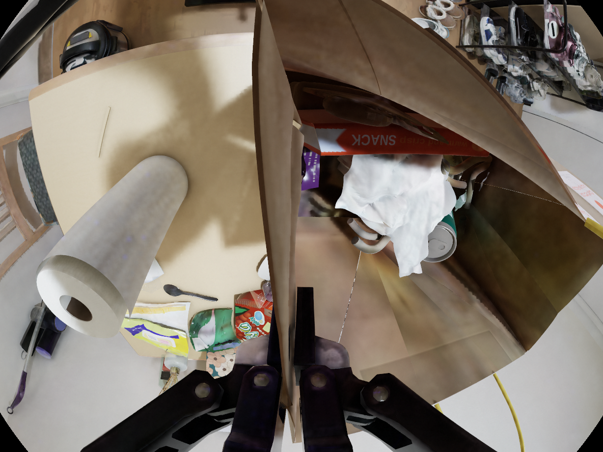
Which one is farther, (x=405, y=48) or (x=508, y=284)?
(x=508, y=284)

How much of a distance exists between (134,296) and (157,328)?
1.506 feet

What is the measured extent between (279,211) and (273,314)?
64 mm

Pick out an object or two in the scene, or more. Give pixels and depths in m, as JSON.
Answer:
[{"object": "white paper towel roll", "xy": [104, 238], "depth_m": 0.174}, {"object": "shoe", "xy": [488, 29], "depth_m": 0.685}, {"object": "wooden chair", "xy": [28, 234], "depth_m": 0.565}, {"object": "crumpled napkin", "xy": [414, 197], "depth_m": 0.219}]

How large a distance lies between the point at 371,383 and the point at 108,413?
3.275 feet

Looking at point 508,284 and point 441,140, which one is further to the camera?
point 508,284

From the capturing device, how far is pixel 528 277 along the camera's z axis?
164mm

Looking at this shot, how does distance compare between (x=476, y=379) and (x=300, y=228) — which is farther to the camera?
(x=300, y=228)

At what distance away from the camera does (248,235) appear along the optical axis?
1.589 ft

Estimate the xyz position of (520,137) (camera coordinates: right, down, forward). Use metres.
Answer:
(0.037, -0.015, 0.028)

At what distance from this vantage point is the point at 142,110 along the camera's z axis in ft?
1.048

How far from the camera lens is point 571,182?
4.31 inches

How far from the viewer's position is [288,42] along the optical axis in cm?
6.2

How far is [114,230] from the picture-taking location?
189 millimetres

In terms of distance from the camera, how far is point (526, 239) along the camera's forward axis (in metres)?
0.175

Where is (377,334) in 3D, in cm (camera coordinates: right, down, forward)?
(6.7, 9.6, 19.5)

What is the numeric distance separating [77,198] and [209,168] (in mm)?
320

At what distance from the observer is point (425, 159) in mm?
207
